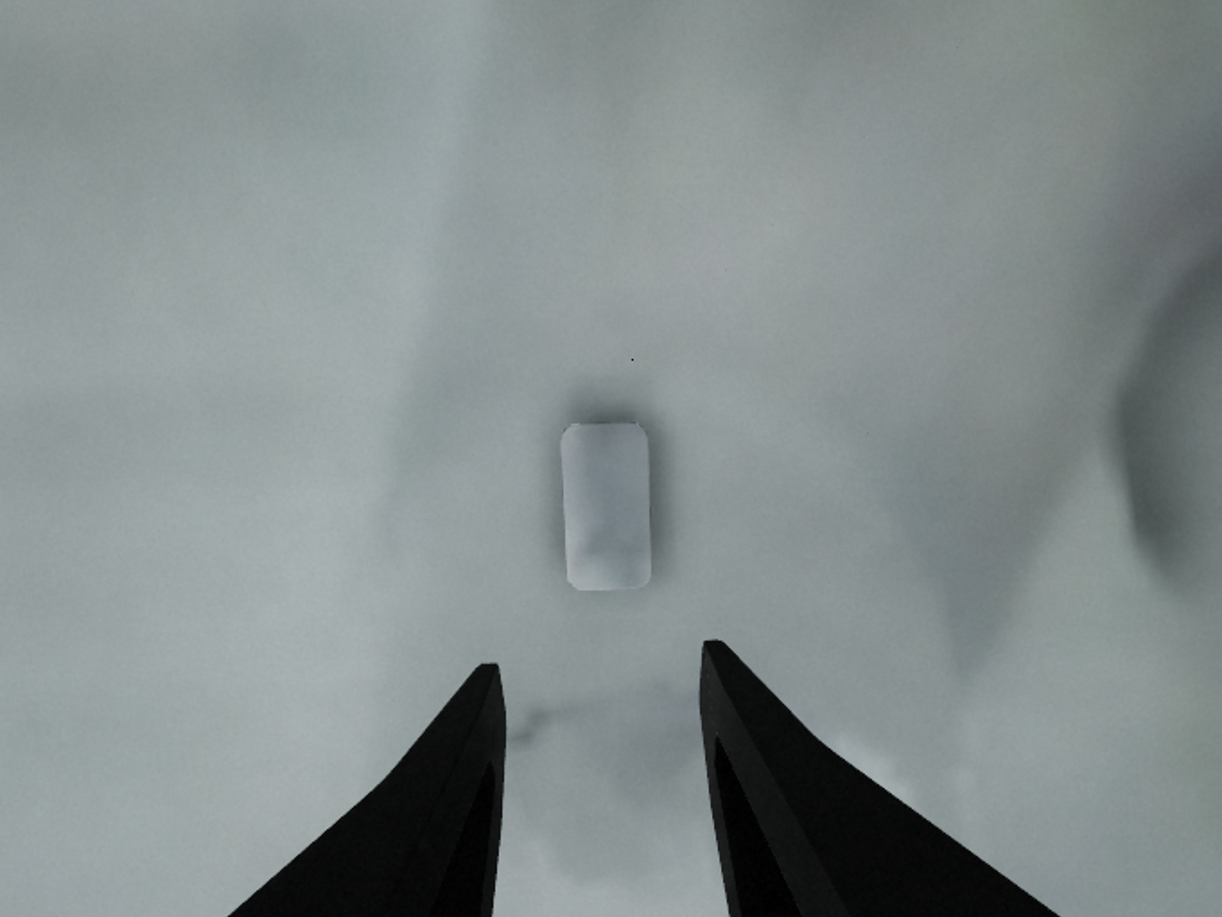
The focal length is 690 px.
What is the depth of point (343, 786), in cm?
16.7
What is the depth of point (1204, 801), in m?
0.176
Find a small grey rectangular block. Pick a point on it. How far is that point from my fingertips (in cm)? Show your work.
Where the fingertips would meet: at (600, 683), depth ≈ 11.3 cm
Small grey rectangular block: at (611, 489), depth ≈ 15.2 cm
Forward = object depth − fingertip depth = 15.2 − 11.3 = 3.9 cm
Right of the fingertips ≈ 0.1 cm
Down from the fingertips ≈ -3.4 cm
Total distance = √(forward² + right² + down²) = √(3.9² + 0.1² + (-3.4)²) = 5.2 cm
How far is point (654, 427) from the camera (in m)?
0.157
